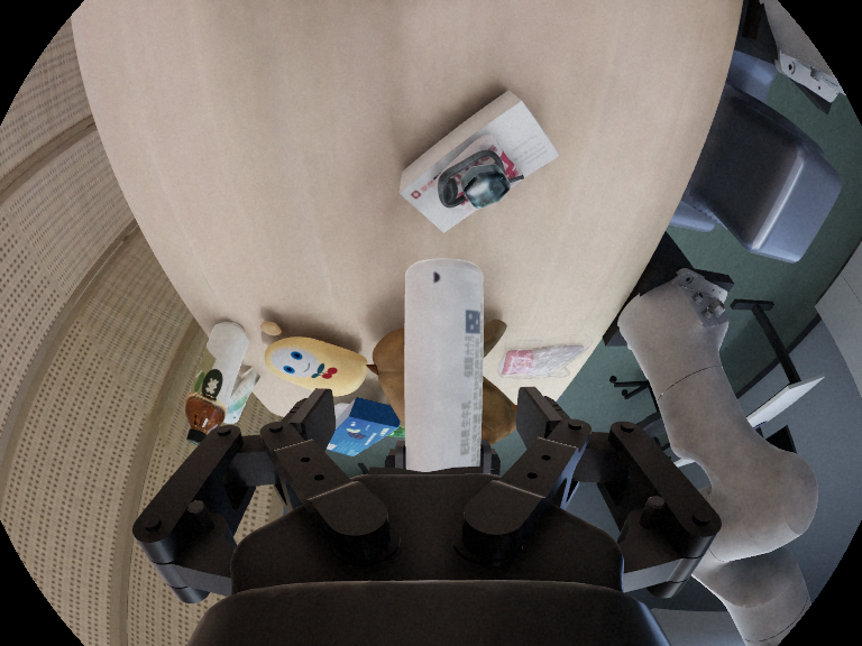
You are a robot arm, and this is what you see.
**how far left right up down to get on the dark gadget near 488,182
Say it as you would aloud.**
Right by five centimetres, up by twelve centimetres.

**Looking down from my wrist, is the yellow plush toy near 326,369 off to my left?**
Yes.

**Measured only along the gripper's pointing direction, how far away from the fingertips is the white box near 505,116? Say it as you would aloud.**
Nine centimetres.

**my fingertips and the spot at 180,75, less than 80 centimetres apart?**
Yes.

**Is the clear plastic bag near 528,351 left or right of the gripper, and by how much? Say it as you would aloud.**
Right by sixteen centimetres.

